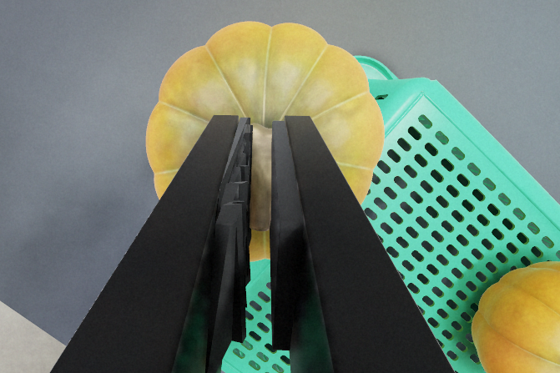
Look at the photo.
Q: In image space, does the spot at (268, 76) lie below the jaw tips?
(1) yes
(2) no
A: 2
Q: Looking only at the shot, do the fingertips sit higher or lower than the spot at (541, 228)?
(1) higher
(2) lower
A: 1
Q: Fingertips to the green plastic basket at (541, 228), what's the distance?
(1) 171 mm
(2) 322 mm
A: 1
